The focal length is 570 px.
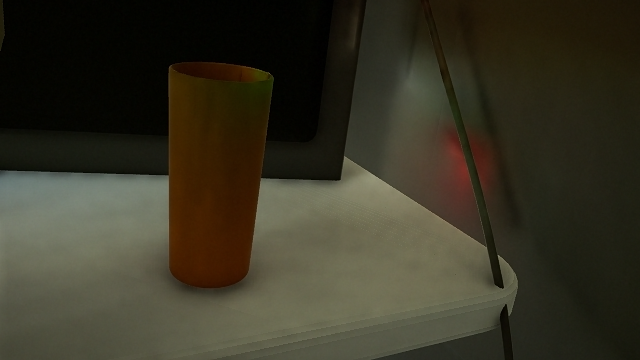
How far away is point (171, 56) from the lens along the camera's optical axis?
445 millimetres

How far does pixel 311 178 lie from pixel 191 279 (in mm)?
219

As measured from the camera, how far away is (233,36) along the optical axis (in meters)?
0.451

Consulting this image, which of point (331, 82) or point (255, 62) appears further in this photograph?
point (331, 82)

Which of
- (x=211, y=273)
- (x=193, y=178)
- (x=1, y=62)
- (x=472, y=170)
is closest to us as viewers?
(x=193, y=178)

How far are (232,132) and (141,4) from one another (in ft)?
0.635

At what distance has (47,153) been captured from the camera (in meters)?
0.459

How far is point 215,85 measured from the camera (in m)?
0.281

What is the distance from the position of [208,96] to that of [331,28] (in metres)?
0.224

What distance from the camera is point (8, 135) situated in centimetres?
44.7

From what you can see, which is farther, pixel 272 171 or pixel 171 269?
pixel 272 171

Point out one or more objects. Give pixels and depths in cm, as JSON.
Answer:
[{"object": "orange tumbler", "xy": [232, 162], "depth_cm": 29.9}]

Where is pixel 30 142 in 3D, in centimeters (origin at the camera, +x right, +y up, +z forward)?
(-23.2, 3.0, 45.3)

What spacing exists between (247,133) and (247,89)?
0.078ft

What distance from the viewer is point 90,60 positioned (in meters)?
0.432

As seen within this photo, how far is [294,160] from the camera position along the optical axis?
513mm

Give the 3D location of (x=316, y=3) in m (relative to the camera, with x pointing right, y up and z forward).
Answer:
(-0.003, 0.143, 0.457)

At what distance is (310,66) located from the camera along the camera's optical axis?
475 millimetres
